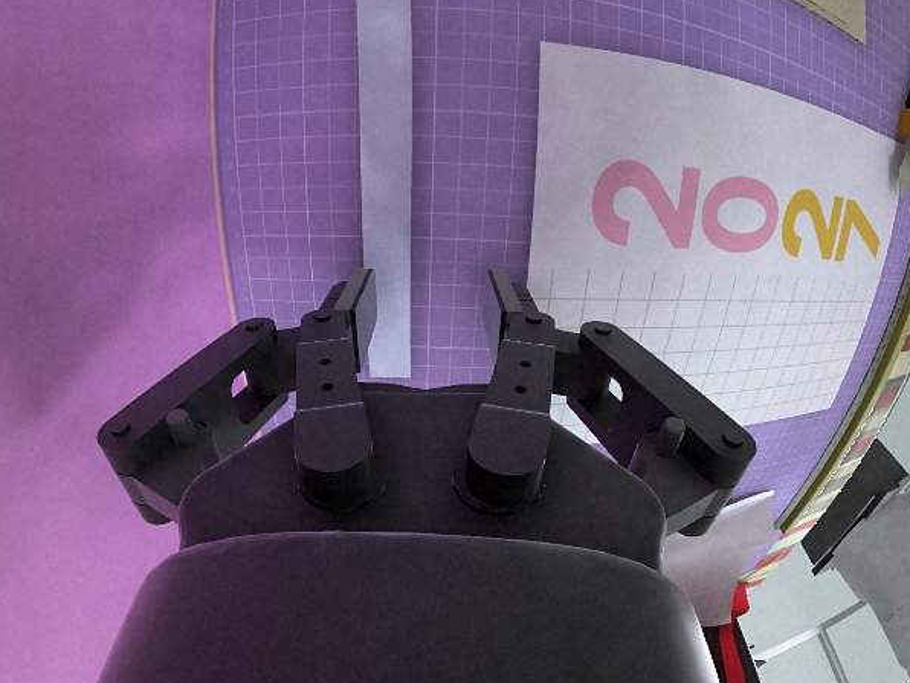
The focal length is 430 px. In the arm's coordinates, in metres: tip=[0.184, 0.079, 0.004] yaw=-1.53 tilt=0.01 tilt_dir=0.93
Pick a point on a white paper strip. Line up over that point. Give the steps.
White paper strip: at (394, 49)
Going straight down, the gripper lands at: (431, 276)
Offset right in the image: about -0.013 m
Offset up in the image: about 0.090 m
Image right, in the arm's axes = (cos(yaw), sin(yaw)) = (cos(-1.53), sin(-1.53)) = (0.041, -0.999)
Image up, in the arm's axes = (-sin(yaw), cos(yaw)) = (0.999, 0.041)
Move = offset right * image right + offset up * image up = -0.013 * (0.041, -0.999) + 0.090 * (0.999, 0.041) = (0.089, 0.017) m
New position = tip + move = (0.184, 0.079) + (0.089, 0.017) = (0.273, 0.096) m
Length of the move = sqrt(0.089^2 + 0.017^2) = 0.091 m
Lined up before moving (within 0.02 m)? 0.091 >= 0.02, so no
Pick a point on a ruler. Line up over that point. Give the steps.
Ruler: at (881, 369)
Going straight down, the gripper lands at: (431, 276)
Offset right in the image: about 0.338 m
Offset up in the image: about -0.061 m
Image right, in the arm's axes = (cos(yaw), sin(yaw)) = (cos(-1.53), sin(-1.53)) = (0.041, -0.999)
Image up, in the arm's axes = (-sin(yaw), cos(yaw)) = (0.999, 0.041)
Move = offset right * image right + offset up * image up = 0.338 * (0.041, -0.999) + (-0.061) * (0.999, 0.041) = (-0.047, -0.340) m
New position = tip + move = (0.184, 0.079) + (-0.047, -0.340) = (0.137, -0.261) m
Length of the move = sqrt((-0.047)^2 + (-0.340)^2) = 0.343 m
Lined up before moving (within 0.02 m)? 0.343 >= 0.02, so no
